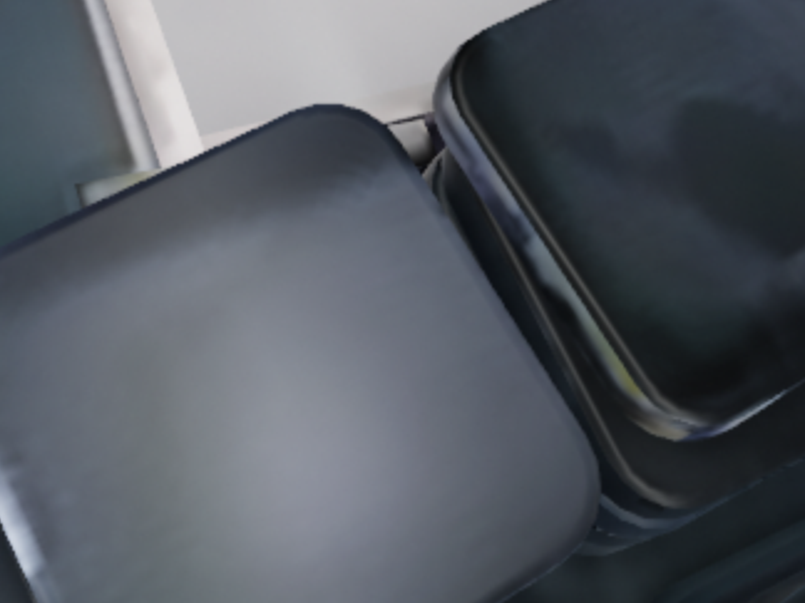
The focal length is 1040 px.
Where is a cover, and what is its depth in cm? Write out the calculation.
Pixel: (214, 405)
Edge pixels: (10, 548), (509, 315)
Size in pixels = √((509 − 10)² + (548 − 315)²) = 551 px
True size ≈ 11.5 cm
Depth = focal length × true size / size in pixels = 1040 × 11.5 / 551 = 21.7 cm
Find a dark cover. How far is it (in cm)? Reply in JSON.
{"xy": [689, 102], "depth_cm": 27.2}
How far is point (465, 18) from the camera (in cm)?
34.5
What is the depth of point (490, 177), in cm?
26.2
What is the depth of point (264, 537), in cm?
21.0
